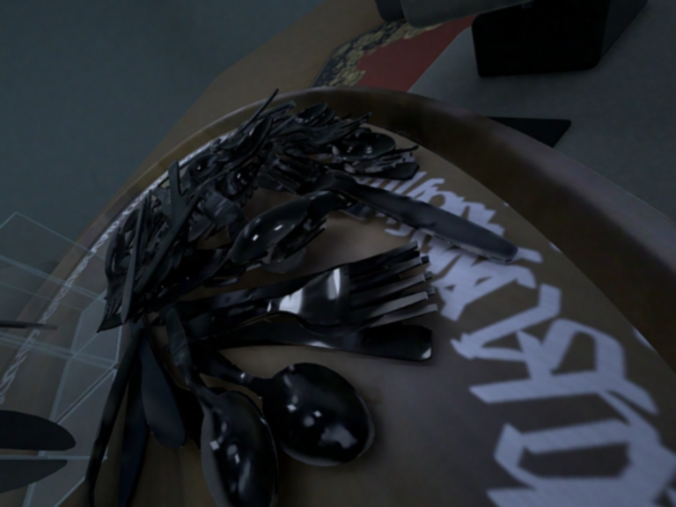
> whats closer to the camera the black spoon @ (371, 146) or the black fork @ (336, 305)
the black fork
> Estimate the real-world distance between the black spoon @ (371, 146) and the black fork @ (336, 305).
124 millimeters
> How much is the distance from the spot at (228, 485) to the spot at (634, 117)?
456 millimeters
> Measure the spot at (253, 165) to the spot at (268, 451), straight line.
175 millimeters
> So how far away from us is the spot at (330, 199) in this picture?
138 millimeters
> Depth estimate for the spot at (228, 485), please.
98 millimeters
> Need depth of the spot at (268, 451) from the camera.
96 millimeters
